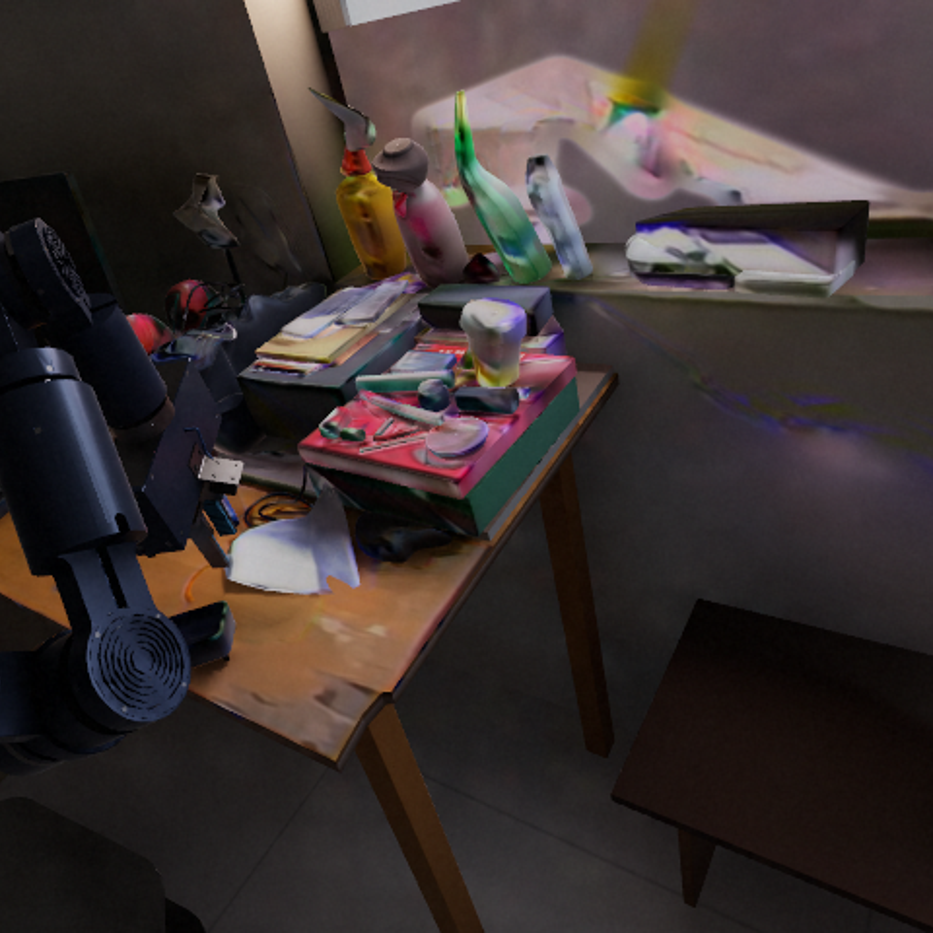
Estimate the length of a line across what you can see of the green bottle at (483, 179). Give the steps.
True size ≈ 21.0 cm
Edges: (454, 124), (536, 281)
Apparent size = √((536 - 454)² + (281 - 124)²) = 177 px
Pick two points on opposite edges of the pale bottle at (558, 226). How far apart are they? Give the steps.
True size ≈ 15.5 cm
Edges: (532, 155), (578, 279)
Apparent size = √((578 - 532)² + (279 - 155)²) = 132 px
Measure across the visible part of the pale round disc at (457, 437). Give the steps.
True size ≈ 6.4 cm
Edges: (431, 451), (487, 423)
Apparent size = √((487 - 431)² + (451 - 423)²) = 63 px
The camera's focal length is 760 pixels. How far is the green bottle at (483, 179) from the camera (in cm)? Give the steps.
Depth = focal length × true size / apparent size = 760 × 21.0 / 177 = 90.2 cm
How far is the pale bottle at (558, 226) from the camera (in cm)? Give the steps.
Depth = focal length × true size / apparent size = 760 × 15.5 / 132 = 89.2 cm
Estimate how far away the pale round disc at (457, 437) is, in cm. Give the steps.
Depth = focal length × true size / apparent size = 760 × 6.4 / 63 = 77.2 cm
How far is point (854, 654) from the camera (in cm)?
97.5
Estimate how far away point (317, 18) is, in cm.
103.5
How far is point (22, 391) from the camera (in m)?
0.468
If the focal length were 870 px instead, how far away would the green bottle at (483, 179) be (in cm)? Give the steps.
Depth = focal length × true size / apparent size = 870 × 21.0 / 177 = 103.2 cm
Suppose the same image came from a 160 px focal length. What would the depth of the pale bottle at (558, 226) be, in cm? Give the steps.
Depth = focal length × true size / apparent size = 160 × 15.5 / 132 = 18.8 cm
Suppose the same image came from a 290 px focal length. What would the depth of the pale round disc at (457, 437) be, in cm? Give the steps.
Depth = focal length × true size / apparent size = 290 × 6.4 / 63 = 29.5 cm
